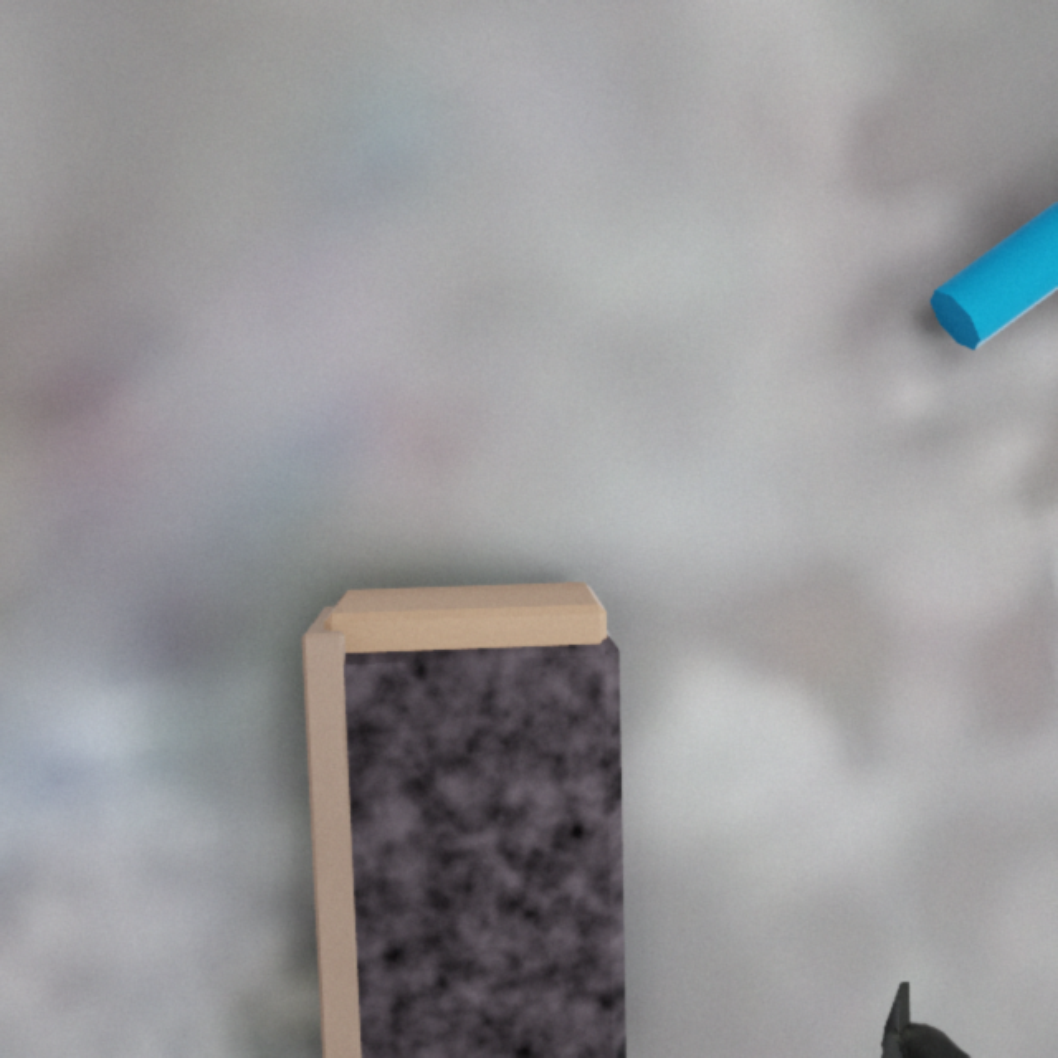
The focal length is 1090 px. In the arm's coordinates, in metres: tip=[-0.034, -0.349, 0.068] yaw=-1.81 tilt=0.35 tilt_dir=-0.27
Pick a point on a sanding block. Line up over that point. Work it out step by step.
Sanding block: at (462, 700)
Going straight down, the gripper lands at: (491, 883)
Gap right in the image ≈ -0.003 m
Gap up in the image ≈ 0.024 m
Image right, in the arm's axes = (cos(yaw), sin(yaw)) = (cos(-1.81), sin(-1.81)) = (-0.237, -0.972)
Image up, in the arm's axes = (-sin(yaw), cos(yaw)) = (0.972, -0.237)
Move = gap right · image right + gap up · image up = -0.003 · (-0.237, -0.972) + 0.024 · (0.972, -0.237) = (0.024, -0.003) m
Target = tip + move = (-0.034, -0.349) + (0.024, -0.003) = (-0.010, -0.352) m
Distance to move = √(0.024² + (-0.003)²) = 0.024 m
Lined up before the move (within 0.02 m)? 0.024 ≥ 0.02, so no
